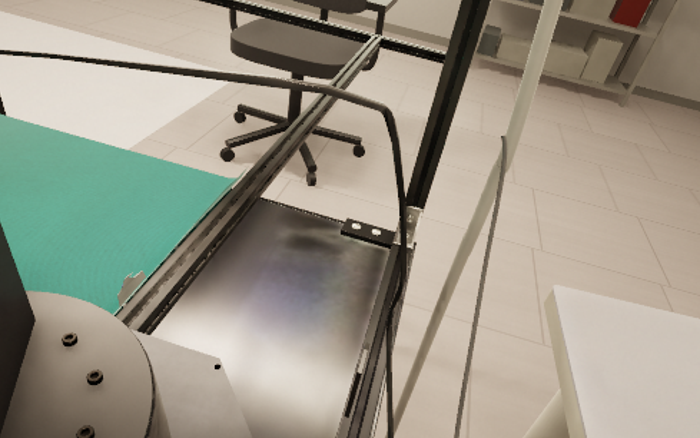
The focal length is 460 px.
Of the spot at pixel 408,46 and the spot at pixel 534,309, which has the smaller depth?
the spot at pixel 408,46
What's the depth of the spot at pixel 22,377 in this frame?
6.7 inches
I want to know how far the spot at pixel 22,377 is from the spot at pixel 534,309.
60.5 inches
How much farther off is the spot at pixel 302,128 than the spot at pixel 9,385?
16.8 inches
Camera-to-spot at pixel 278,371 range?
12.8 inches
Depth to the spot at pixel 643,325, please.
17.6 inches
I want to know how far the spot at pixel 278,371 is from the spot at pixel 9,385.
7.2 inches
